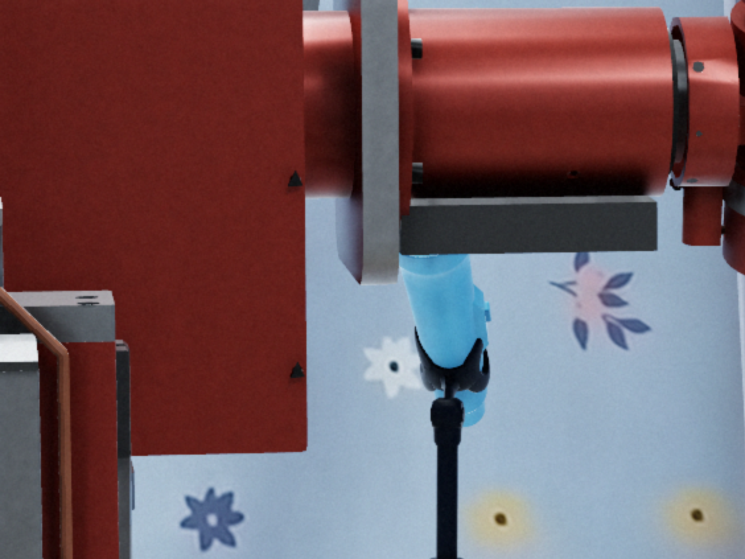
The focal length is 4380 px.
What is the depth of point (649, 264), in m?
2.65
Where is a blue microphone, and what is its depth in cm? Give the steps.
Location: (444, 307)
Edges: (412, 314), (483, 294)
Size in the image = √((483 - 412)² + (314 - 294)²) = 74 px
True size ≈ 3.9 cm
Depth = focal length · true size / size in the image = 4380 · 3.9 / 74 = 230.8 cm
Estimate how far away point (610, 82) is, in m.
1.85
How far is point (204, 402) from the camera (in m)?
1.79
